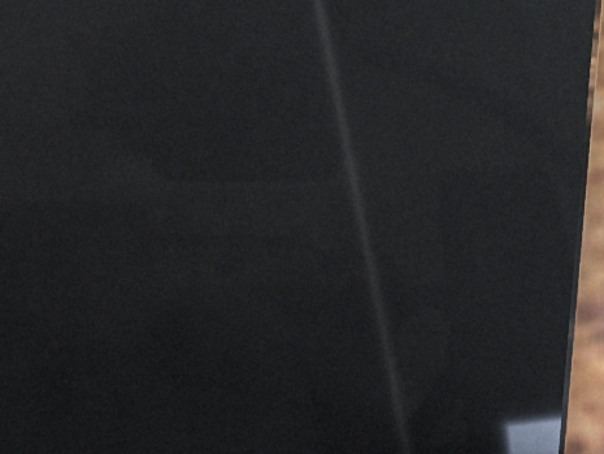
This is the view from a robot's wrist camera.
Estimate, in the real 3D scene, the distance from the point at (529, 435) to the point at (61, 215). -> About 56mm
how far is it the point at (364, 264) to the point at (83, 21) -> About 39mm
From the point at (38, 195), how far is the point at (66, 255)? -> About 7mm
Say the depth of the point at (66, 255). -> About 139mm
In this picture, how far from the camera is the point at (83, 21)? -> About 136mm
